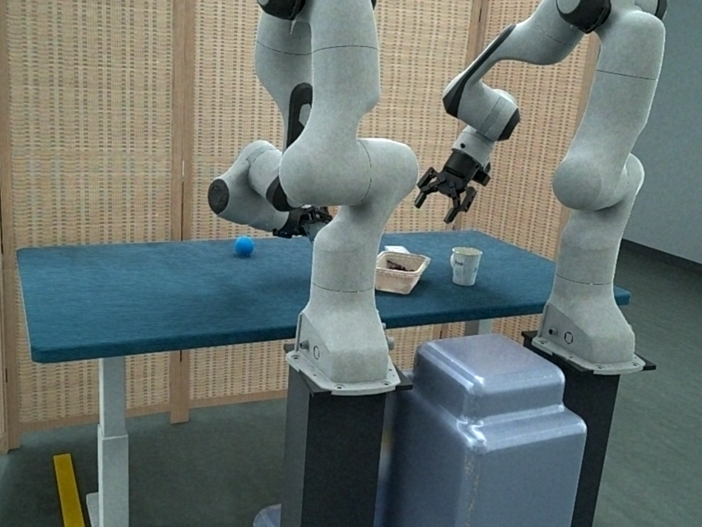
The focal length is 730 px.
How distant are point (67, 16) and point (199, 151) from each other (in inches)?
21.17

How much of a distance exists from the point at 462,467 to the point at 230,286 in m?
0.723

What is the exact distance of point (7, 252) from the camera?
2178 millimetres

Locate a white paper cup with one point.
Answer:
[466,259]

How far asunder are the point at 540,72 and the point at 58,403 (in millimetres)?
1890

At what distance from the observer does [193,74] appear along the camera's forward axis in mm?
2275

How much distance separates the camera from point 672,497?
233.2 centimetres

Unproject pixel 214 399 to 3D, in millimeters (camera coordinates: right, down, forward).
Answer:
(-484, 483, 2606)

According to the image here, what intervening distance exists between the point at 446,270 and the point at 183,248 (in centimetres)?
70.2

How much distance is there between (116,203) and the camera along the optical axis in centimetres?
228.2

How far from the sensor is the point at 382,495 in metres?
1.442

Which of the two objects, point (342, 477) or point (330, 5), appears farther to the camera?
point (342, 477)

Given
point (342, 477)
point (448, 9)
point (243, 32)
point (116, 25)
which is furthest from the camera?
point (448, 9)

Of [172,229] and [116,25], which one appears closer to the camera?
[116,25]

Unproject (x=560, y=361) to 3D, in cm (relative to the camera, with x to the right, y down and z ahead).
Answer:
(39.5, 18.3, 137.2)

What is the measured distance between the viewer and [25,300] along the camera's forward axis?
148.3 cm

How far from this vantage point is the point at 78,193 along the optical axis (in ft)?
7.300

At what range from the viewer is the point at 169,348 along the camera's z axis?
1.355m
